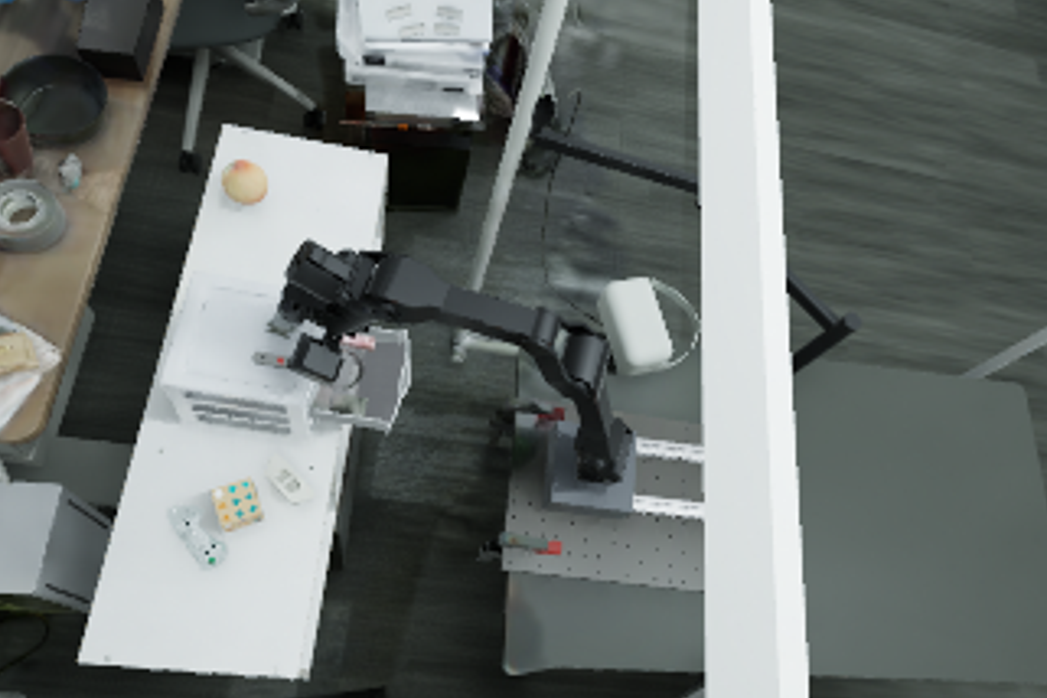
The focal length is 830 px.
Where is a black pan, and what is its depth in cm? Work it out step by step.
Pixel: (63, 109)
Edge pixels: (24, 59), (91, 138)
Size in the image = √((91 - 24)² + (138 - 59)²) = 104 px
Real size ≈ 18.9 cm
Depth = focal length · real size / size in the image = 830 · 18.9 / 104 = 150.8 cm
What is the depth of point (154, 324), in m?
2.178
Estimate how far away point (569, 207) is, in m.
2.613
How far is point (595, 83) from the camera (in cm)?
282.1
